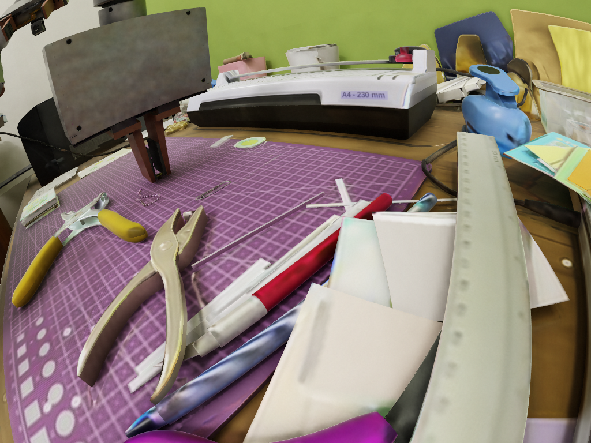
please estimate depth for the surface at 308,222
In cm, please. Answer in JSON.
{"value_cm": 15.5}
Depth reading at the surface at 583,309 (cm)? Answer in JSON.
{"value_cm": 7.2}
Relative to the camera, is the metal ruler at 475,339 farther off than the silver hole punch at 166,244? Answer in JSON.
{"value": false}
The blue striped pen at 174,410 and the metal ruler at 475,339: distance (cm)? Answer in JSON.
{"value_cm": 9.1}
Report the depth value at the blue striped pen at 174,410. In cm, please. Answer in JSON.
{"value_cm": 6.8}
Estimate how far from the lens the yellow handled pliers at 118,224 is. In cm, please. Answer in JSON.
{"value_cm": 16.7}
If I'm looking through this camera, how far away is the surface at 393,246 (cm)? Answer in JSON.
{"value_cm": 11.0}
